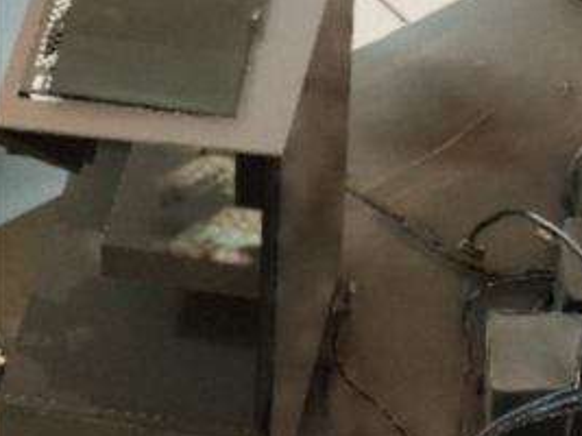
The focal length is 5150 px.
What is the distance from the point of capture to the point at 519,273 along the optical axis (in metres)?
3.842

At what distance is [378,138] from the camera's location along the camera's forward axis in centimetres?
394.9

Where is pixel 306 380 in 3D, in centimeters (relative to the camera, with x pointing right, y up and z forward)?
(1.1, -11.7, 371.5)

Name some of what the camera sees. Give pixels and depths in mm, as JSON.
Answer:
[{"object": "black cable", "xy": [467, 249], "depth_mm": 3826}]

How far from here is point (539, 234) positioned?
388.0 cm

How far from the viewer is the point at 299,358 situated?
3653 mm

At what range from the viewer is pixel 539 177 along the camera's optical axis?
12.872ft

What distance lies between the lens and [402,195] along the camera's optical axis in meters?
3.905

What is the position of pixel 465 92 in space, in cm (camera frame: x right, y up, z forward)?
(13.5, 9.7, 398.8)

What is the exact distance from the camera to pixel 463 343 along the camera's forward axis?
379.6cm

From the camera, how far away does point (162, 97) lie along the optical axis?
339.9 centimetres
